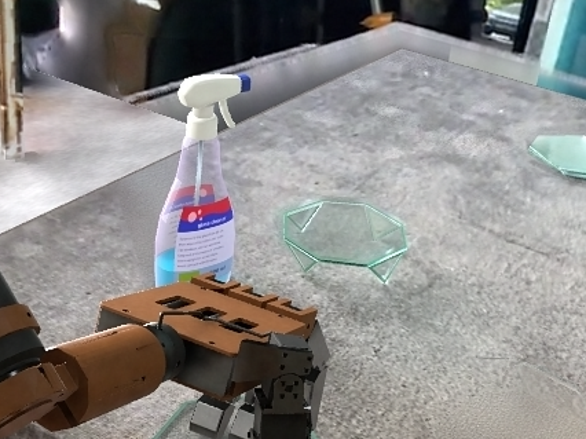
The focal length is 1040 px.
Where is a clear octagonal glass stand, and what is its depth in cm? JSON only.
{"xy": [377, 233], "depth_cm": 126.6}
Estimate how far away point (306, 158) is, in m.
1.534
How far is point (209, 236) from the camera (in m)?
1.129
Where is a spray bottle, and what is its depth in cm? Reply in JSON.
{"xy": [191, 252], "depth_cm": 112.4}
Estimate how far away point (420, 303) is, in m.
1.201
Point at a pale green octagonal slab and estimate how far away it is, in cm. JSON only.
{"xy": [585, 149], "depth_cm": 164.3}
